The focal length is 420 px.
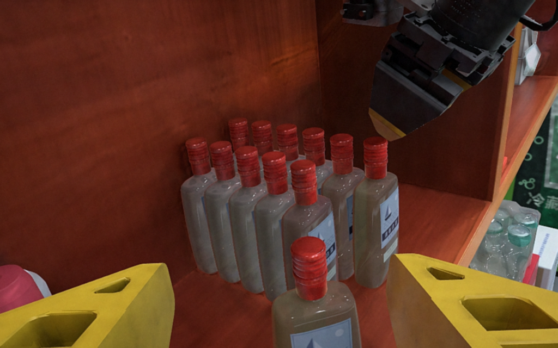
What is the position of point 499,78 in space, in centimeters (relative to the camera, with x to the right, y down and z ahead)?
(26.0, -11.3, 50.0)

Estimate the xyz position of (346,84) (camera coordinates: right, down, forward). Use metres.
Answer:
(0.100, -0.133, 0.628)

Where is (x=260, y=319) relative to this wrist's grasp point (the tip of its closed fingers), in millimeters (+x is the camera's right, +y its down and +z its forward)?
(-18, 124, 334)

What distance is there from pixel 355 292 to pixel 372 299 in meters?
0.020

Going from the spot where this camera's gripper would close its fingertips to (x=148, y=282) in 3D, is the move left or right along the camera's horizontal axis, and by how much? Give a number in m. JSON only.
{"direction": "left", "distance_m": 0.025}

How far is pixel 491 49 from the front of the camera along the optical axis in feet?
0.990

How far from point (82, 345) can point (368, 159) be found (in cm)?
36.1

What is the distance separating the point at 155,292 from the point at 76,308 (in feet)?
0.054

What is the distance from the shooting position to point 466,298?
70 mm

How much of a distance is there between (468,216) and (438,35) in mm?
319

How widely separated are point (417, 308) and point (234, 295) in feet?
1.341

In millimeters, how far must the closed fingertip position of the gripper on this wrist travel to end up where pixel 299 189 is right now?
279

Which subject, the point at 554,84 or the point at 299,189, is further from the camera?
the point at 554,84

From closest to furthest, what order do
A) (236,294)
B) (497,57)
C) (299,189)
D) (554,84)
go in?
(497,57), (299,189), (236,294), (554,84)

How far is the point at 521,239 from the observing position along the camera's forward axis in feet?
3.609

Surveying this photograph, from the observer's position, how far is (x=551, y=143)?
1.620 m

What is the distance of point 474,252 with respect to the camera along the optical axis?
0.534 meters

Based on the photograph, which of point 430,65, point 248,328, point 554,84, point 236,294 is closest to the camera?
point 430,65

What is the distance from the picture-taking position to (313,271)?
0.263 m

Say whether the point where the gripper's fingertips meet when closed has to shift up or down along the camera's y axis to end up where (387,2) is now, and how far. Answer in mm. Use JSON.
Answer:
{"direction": "up", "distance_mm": 158}

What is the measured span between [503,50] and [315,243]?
0.208 metres

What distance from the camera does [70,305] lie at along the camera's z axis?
7.2 cm

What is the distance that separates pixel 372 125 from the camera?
63.1 cm

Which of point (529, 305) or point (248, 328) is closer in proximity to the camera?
point (529, 305)

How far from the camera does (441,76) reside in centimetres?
30.9

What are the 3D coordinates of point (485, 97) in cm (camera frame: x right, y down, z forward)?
(25.2, -9.4, 51.9)

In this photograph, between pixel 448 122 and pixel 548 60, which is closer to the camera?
pixel 448 122
